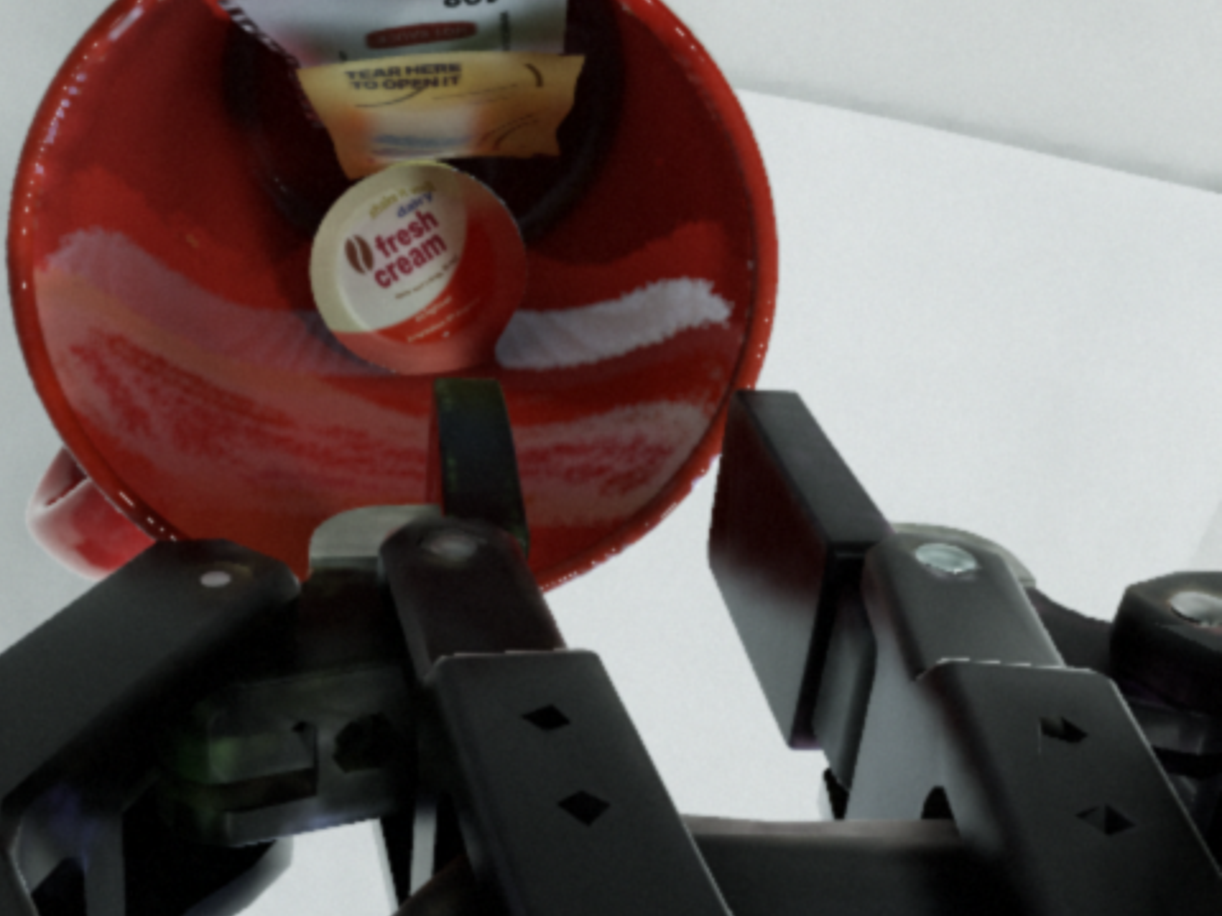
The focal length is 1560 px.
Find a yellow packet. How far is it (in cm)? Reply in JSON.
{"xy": [399, 126], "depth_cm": 23.2}
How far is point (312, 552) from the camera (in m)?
0.134
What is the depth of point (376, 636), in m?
0.122
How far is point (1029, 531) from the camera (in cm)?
31.7
